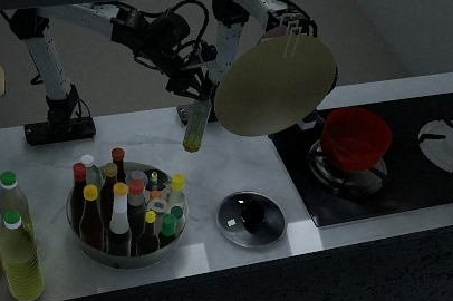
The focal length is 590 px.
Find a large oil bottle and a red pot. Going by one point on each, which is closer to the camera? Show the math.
Large oil bottle: at (17, 246), depth ≈ 120.3 cm
Red pot: at (347, 134), depth ≈ 173.3 cm
Comparison: 120.3 < 173.3
Closer: large oil bottle
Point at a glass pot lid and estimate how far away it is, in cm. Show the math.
Location: (260, 226)
Edge pixels: (216, 219), (286, 219)
Apparent span = 286 - 216 = 70 px
True span ≈ 19.1 cm
Distance from the camera = focal length · true span / apparent span = 590 · 19.1 / 70 = 161.0 cm
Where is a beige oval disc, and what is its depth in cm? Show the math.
Location: (266, 98)
Edge pixels: (215, 114), (333, 55)
Apparent span = √((333 - 215)² + (114 - 55)²) = 132 px
True span ≈ 22.2 cm
Distance from the camera = focal length · true span / apparent span = 590 · 22.2 / 132 = 99.2 cm
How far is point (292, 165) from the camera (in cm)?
170.7
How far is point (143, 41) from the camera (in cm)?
135.3
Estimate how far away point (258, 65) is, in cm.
96.5
